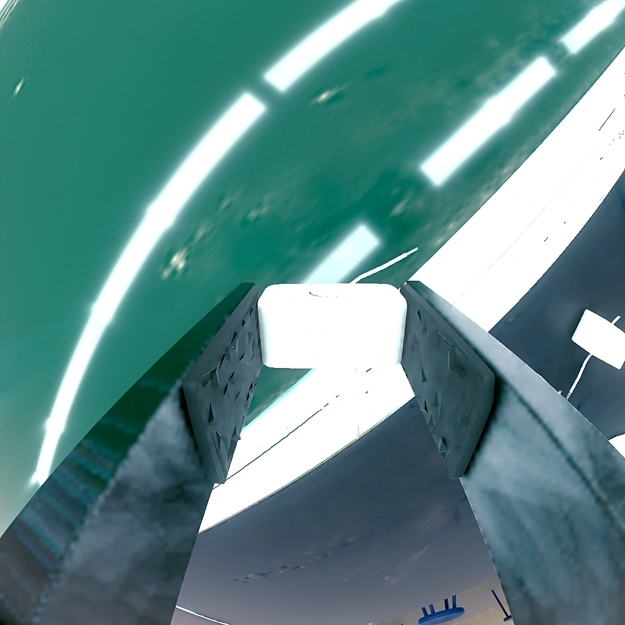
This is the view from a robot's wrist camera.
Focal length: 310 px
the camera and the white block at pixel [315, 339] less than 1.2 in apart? No.
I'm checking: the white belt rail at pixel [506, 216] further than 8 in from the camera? No.
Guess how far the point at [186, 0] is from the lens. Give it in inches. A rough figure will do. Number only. 3
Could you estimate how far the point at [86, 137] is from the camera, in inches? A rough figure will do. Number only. 4
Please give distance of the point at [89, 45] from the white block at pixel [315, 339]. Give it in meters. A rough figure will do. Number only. 0.17
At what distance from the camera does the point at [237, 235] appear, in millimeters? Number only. 113
